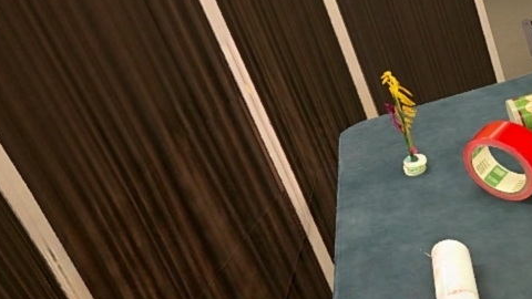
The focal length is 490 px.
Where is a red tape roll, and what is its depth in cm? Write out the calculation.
Position in the image: (502, 178)
Edge pixels: (483, 188), (531, 130)
Apparent size = sqrt((531 - 483)^2 + (188 - 130)^2) = 75 px
Physical size ≈ 11.0 cm
Distance = focal length * physical size / apparent size = 490 * 11.0 / 75 = 71.9 cm
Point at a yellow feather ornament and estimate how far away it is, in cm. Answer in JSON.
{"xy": [413, 165], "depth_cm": 81.0}
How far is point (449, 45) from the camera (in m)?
1.600
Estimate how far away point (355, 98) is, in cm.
149.0
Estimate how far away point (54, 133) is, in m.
0.816
